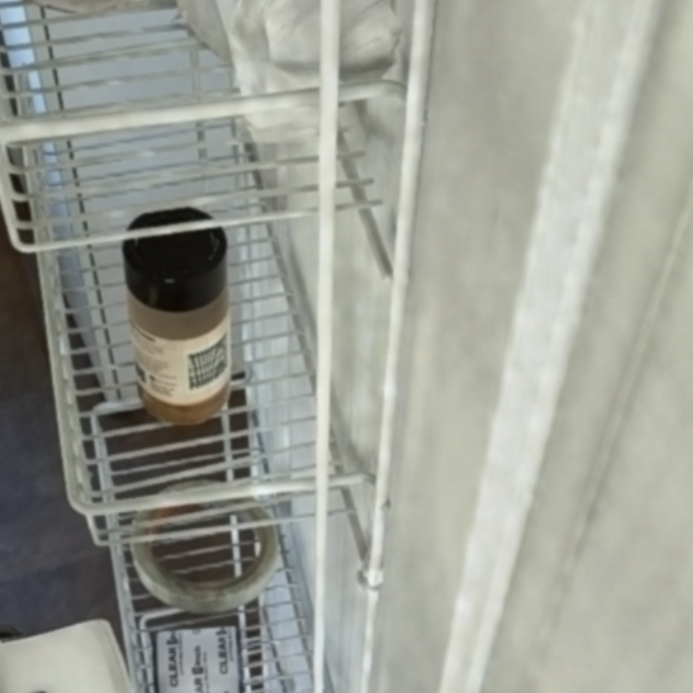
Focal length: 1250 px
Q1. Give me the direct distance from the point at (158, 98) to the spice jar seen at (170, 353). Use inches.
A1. 5.5 inches

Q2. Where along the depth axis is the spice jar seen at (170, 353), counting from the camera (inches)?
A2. 21.2 inches

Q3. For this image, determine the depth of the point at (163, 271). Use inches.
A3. 19.9 inches

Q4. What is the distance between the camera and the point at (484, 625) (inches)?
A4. 15.7 inches

